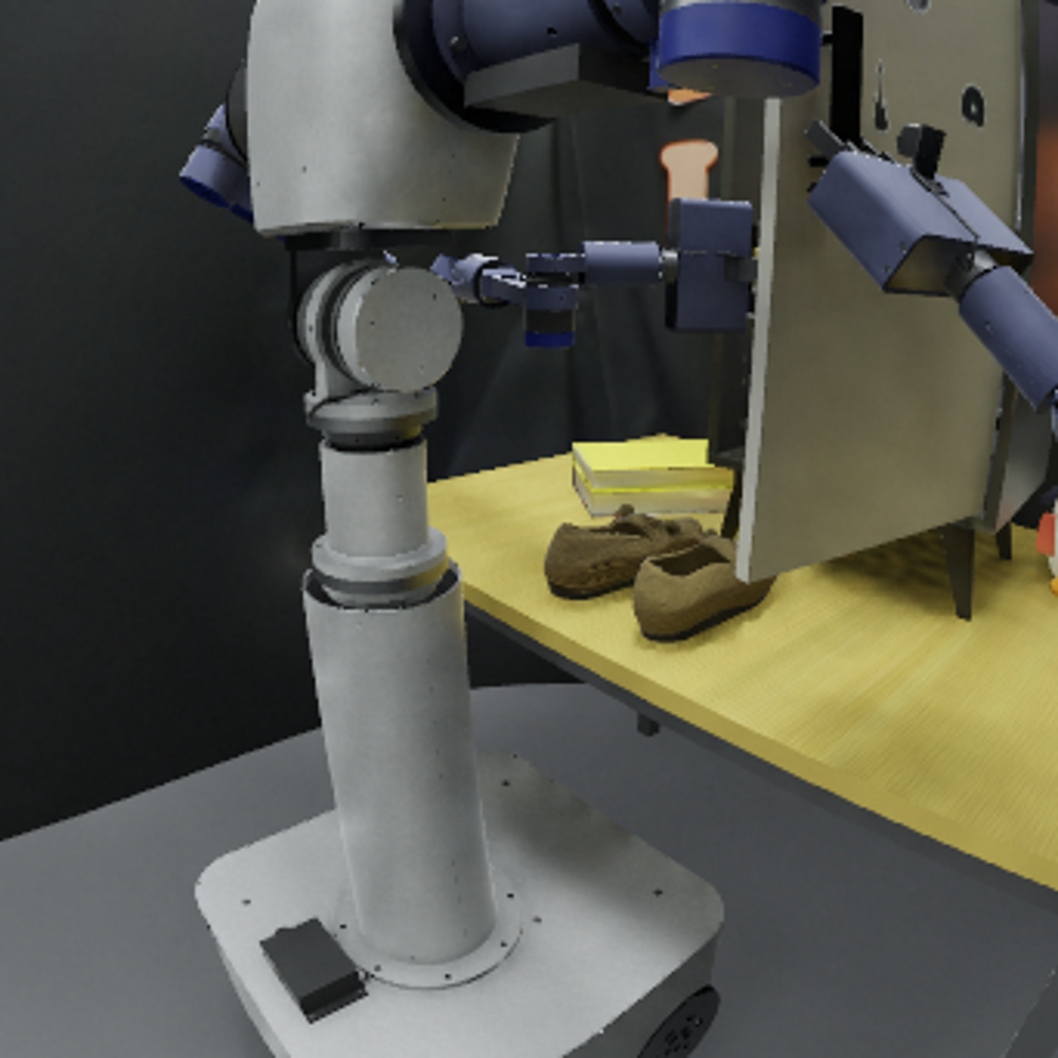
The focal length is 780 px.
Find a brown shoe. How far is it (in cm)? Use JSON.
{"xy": [688, 583], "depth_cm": 78.4}
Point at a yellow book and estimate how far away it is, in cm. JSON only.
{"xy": [607, 471], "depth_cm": 116.3}
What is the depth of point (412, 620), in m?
0.681
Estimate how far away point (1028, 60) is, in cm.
66.6
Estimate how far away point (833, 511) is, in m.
0.666
